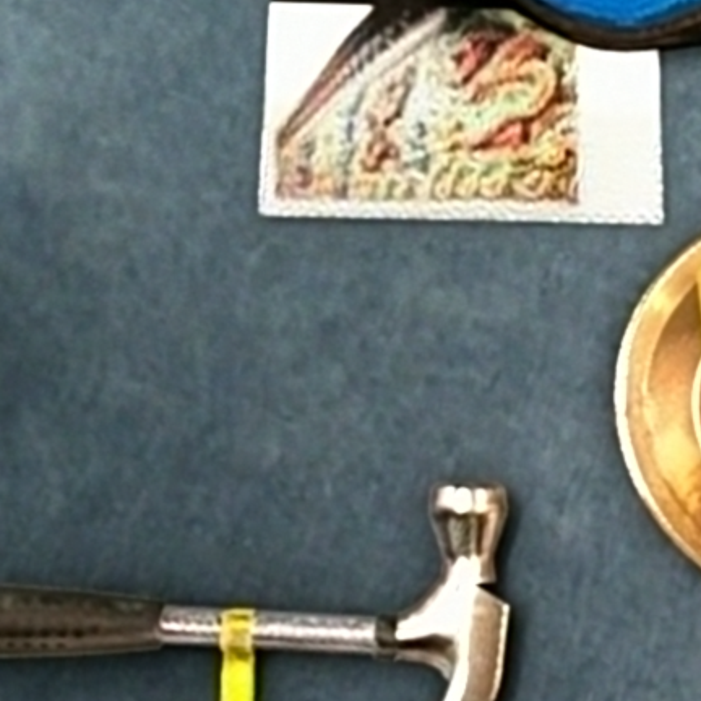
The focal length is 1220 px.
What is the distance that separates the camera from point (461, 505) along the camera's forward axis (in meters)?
0.387

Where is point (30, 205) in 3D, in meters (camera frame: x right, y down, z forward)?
(-0.111, -0.052, 0.445)

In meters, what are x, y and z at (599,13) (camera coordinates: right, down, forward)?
(0.089, -0.121, 0.424)

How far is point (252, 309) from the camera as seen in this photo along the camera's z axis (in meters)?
0.432

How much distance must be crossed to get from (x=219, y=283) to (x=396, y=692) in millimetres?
150

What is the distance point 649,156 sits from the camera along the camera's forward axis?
42.6 centimetres

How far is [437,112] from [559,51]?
5.1 centimetres

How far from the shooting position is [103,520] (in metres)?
0.423

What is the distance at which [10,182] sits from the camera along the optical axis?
44.7 centimetres

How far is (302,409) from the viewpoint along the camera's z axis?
424 mm

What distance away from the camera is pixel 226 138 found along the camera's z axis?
44.3cm

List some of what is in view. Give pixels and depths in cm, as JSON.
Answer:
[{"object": "hammer", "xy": [21, 619], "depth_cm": 39.7}, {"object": "photo card", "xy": [461, 67], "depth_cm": 43.8}]

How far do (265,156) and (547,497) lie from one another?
0.511ft

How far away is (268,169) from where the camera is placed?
43.7 centimetres

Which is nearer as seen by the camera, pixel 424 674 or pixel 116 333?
pixel 424 674

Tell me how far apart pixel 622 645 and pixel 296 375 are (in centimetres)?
14.2
